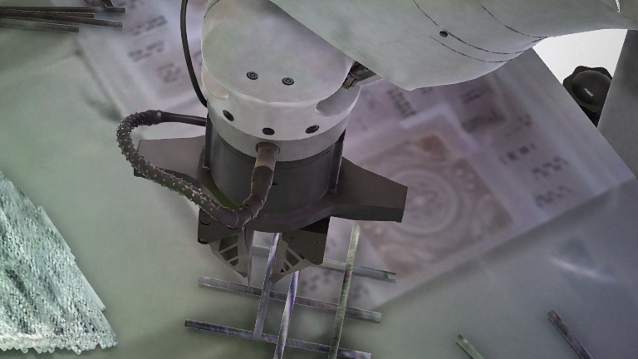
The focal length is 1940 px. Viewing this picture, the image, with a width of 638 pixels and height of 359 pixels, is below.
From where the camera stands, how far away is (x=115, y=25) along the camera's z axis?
4.192ft

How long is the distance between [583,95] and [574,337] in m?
0.945

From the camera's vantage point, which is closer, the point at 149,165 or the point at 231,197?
the point at 149,165

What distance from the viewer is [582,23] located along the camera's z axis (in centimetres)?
72.5

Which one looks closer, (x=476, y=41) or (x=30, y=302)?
(x=476, y=41)

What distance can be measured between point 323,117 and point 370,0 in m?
0.171

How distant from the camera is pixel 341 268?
118.2cm

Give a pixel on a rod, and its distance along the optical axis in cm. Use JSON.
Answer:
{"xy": [376, 272], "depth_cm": 118.1}

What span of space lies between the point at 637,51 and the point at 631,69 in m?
0.019

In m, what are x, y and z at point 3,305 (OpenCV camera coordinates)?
(-0.187, 0.075, 1.146)

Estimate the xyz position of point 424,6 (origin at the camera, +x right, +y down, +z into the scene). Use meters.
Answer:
(0.042, -0.070, 0.777)

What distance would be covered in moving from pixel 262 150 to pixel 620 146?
418 millimetres

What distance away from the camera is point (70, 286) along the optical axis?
3.808 ft

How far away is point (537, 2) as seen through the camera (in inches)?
28.53

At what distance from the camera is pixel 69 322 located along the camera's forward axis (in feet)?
3.770

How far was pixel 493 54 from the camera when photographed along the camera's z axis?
2.630 ft

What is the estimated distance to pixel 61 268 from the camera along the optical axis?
45.93 inches

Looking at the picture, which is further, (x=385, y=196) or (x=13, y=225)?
(x=13, y=225)
